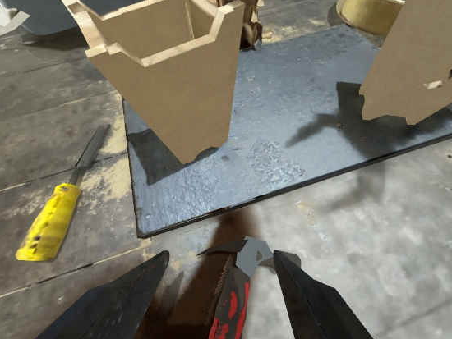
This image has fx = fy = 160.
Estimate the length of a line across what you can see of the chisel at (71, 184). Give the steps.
Real span ≈ 24.0 cm
Edges: (32, 260), (104, 124)
Apparent span = √((104 − 32)² + (260 − 124)²) = 154 px
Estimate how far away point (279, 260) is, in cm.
7.6
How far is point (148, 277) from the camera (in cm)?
6.7
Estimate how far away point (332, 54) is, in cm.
35.0
